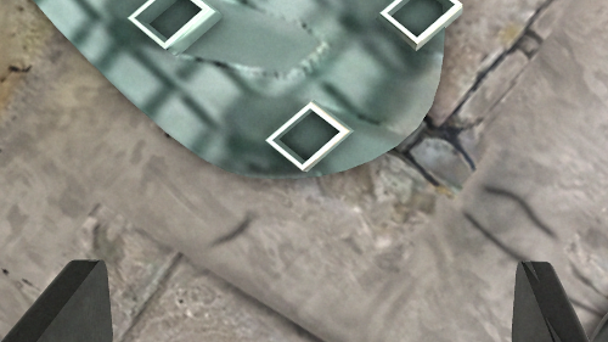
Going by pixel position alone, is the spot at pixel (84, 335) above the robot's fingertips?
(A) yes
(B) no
(B)
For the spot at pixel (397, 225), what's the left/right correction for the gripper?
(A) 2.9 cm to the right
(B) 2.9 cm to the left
(A)
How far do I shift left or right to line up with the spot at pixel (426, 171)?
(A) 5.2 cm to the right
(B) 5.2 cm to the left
(A)
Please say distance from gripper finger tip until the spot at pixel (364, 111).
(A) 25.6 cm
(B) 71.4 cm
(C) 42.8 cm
(C)
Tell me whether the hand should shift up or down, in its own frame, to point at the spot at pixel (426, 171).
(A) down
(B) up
(A)
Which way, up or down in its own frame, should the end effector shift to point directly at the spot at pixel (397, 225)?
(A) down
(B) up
(A)
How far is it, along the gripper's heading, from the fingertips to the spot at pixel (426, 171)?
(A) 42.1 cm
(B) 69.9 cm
(A)
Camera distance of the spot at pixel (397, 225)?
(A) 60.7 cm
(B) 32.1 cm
(A)
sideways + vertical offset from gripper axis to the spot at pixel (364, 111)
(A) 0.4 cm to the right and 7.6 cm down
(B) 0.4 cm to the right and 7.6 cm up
(A)
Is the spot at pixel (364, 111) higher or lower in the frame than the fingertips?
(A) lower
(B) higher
(B)
